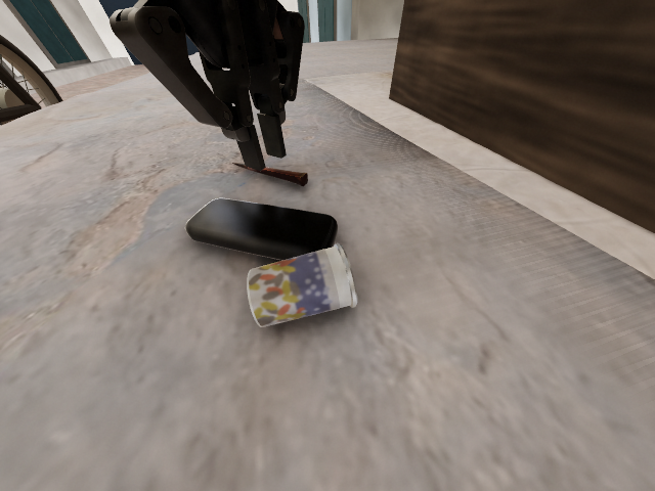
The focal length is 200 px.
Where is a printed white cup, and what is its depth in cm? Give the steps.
Location: (305, 278)
Edges: (247, 297), (352, 273)
Span in the image = √((352 - 247)² + (297 - 273)²) = 108 px
Real span ≈ 4.9 cm
Distance from the camera = focal length · real span / span in the image = 200 · 4.9 / 108 = 9.1 cm
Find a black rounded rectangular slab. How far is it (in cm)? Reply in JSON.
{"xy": [292, 232], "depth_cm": 14.0}
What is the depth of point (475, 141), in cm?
26.6
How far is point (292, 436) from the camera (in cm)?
8.1
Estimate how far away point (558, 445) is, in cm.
7.7
